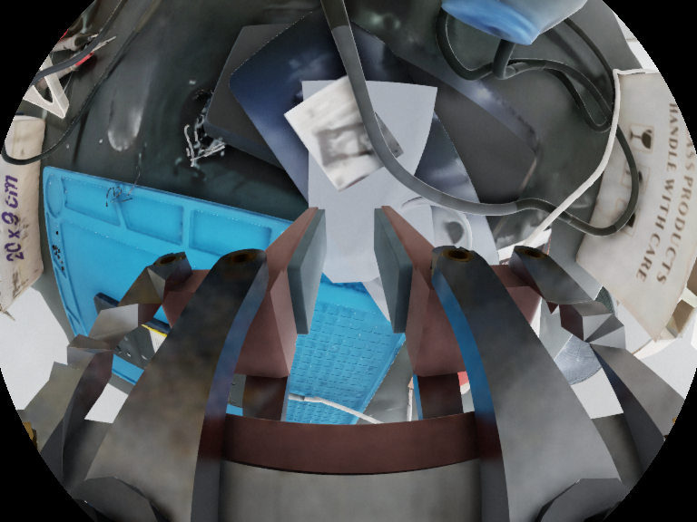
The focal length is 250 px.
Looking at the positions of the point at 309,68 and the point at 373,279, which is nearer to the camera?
the point at 309,68

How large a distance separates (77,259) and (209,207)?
0.172 m

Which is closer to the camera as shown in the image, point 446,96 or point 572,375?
point 446,96

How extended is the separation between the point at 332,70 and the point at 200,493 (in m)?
0.133

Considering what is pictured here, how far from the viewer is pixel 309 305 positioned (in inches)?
2.48

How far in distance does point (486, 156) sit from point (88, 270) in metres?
0.310

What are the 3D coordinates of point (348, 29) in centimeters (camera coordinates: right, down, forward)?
(0.0, -10.0, 7.5)

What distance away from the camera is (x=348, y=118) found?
9.8 cm

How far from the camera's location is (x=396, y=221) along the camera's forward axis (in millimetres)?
82

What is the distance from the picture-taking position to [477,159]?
109 mm

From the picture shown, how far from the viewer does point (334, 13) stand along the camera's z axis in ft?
0.231

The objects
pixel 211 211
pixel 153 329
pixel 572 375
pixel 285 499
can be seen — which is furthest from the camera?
pixel 572 375

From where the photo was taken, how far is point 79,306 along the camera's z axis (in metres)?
0.153

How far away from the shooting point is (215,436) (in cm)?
1.5

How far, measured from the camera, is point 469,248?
12.7cm

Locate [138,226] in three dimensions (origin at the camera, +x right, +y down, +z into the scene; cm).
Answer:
(-14.1, -2.3, 12.6)

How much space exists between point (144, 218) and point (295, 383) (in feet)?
0.547
